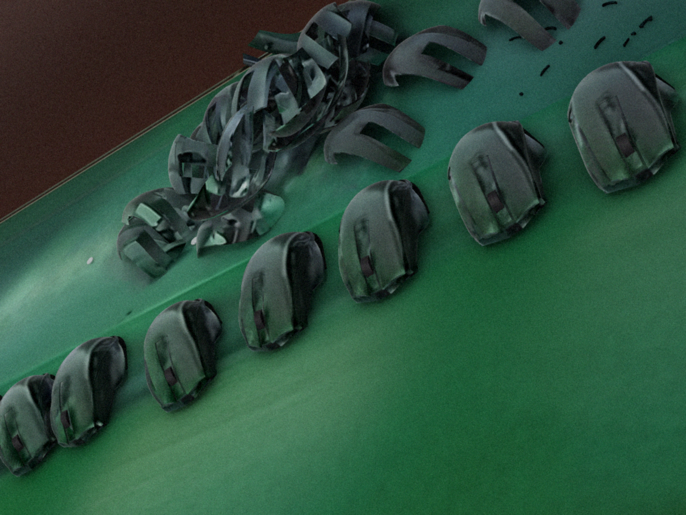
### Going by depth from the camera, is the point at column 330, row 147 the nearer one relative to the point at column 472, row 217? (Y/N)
N

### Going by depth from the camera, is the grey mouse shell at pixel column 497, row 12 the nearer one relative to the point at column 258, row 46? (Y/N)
Y

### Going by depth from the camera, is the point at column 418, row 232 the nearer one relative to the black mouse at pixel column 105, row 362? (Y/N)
Y

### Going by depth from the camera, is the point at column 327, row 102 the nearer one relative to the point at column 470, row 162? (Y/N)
N

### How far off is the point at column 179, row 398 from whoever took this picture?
892 millimeters

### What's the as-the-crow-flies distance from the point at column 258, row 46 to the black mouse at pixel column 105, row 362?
363 millimeters

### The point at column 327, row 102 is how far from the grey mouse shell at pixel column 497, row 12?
179 millimeters

